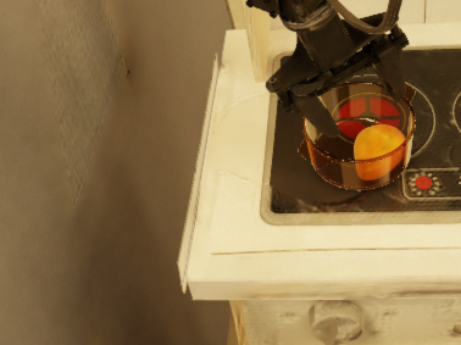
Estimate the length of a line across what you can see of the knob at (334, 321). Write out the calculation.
Physical span ≈ 4.2 cm
Edges: (314, 337), (357, 304)
Apparent span = √((357 − 314)² + (337 − 304)²) = 54 px
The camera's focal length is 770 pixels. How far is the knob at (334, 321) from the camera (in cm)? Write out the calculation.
Distance = focal length × physical span ÷ apparent span = 770 × 4.2 ÷ 54 = 59.9 cm
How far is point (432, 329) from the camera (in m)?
0.58
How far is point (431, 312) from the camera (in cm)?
56.5
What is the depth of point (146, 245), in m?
0.92
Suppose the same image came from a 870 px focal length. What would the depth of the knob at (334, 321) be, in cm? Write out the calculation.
Distance = focal length × physical span ÷ apparent span = 870 × 4.2 ÷ 54 = 67.7 cm
